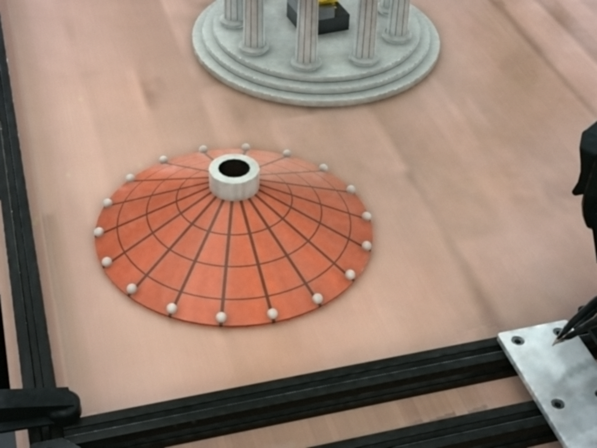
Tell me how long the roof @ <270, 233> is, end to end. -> around 0.204 metres
